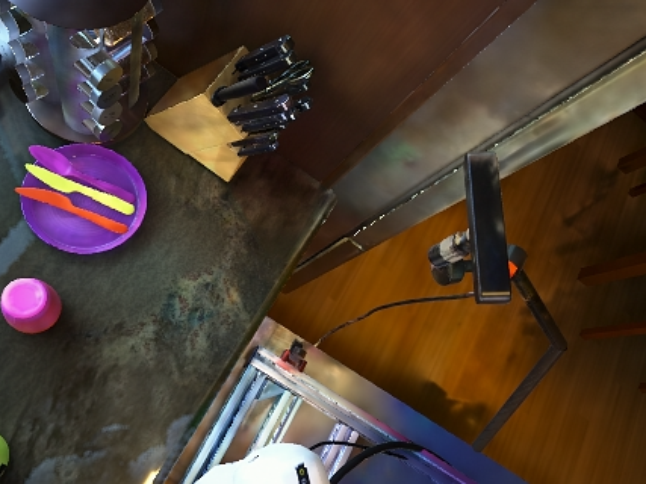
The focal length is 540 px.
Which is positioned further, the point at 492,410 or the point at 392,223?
the point at 492,410

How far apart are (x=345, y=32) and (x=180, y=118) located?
0.312 meters

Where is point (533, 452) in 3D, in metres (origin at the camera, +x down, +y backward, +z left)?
(0.837, -2.137, -0.834)

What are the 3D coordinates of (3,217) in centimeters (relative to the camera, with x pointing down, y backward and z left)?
(-3.9, -83.3, 49.6)

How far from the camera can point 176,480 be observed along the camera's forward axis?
0.875m

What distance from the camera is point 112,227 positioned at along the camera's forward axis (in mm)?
878

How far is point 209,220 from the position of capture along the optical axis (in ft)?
3.119

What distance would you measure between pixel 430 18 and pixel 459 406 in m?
1.746

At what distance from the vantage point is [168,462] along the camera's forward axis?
83.2cm

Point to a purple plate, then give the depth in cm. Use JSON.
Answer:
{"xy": [86, 159], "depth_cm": 89.7}

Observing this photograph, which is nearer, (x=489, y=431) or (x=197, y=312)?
(x=197, y=312)

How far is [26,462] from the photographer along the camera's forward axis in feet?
2.512

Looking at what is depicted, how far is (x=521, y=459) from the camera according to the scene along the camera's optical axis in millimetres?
2110

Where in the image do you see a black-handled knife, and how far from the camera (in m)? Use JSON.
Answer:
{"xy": [254, 126], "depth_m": 0.784}

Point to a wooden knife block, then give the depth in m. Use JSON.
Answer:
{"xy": [215, 150], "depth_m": 0.895}

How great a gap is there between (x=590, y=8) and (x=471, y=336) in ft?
5.770

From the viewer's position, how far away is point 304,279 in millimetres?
1628

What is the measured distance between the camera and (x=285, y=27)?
0.750 meters

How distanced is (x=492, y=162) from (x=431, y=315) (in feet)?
5.214

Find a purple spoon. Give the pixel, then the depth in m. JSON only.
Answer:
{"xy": [58, 159], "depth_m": 0.861}

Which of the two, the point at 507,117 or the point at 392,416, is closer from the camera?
the point at 507,117
